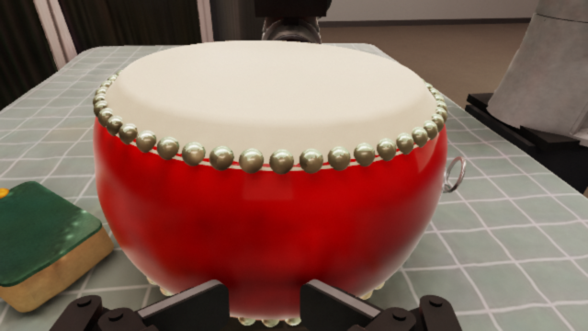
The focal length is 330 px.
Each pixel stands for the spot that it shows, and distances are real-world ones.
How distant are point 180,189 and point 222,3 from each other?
1.236 m

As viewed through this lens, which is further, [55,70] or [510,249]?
[55,70]

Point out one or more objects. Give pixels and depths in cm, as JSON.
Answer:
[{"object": "red drum", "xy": [305, 165], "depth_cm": 13.9}]

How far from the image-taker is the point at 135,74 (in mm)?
193

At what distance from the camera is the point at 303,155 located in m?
0.139

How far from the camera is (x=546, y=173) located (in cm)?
38.2

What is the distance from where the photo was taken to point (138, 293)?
9.44 inches

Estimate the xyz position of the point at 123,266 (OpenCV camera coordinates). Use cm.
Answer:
(-13.3, 7.8, 26.0)

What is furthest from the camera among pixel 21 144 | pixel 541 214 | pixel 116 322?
pixel 21 144

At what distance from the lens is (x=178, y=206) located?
0.483ft

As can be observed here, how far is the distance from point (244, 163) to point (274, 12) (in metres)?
0.342

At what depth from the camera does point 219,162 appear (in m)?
0.137

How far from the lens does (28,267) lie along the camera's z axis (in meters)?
0.219

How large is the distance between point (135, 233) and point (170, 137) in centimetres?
5.7

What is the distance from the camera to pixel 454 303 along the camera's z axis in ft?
0.782

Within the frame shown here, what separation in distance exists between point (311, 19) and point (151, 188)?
1.235ft

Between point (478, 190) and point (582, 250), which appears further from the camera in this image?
point (478, 190)

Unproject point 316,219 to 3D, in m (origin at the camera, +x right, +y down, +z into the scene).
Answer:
(0.010, 0.023, 0.146)
